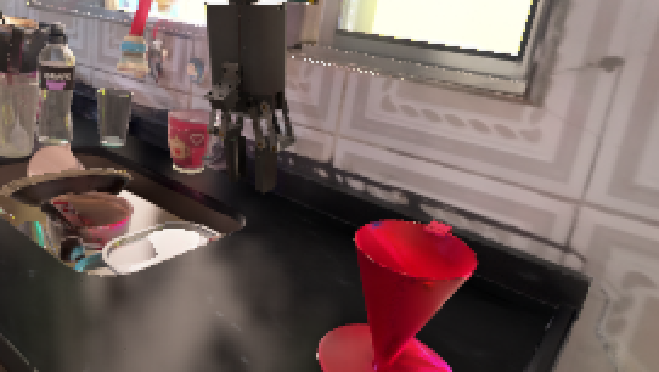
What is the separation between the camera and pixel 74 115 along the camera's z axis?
1.144 meters

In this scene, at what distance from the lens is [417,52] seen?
0.787 meters

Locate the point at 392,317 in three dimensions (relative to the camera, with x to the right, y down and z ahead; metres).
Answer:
(0.045, 0.107, 0.477)

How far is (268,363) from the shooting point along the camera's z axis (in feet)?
1.660

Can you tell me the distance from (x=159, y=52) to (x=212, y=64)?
51.1 centimetres

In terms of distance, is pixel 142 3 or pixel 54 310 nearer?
pixel 54 310

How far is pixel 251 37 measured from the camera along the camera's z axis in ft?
1.719

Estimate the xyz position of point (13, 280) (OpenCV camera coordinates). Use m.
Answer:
(-0.345, 0.103, 0.522)

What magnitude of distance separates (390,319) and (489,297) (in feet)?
0.927

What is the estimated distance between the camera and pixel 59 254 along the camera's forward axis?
2.257 ft

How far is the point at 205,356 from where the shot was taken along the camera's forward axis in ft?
1.616

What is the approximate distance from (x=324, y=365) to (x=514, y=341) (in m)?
0.234

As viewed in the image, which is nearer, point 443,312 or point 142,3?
point 443,312

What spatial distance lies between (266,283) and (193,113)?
17.70 inches

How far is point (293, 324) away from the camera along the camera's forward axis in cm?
57.2

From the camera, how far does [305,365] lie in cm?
51.6

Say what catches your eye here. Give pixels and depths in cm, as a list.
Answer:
- bowl (113, 212): 78.9 cm
- clear drinking glass (25, 105): 81.0 cm
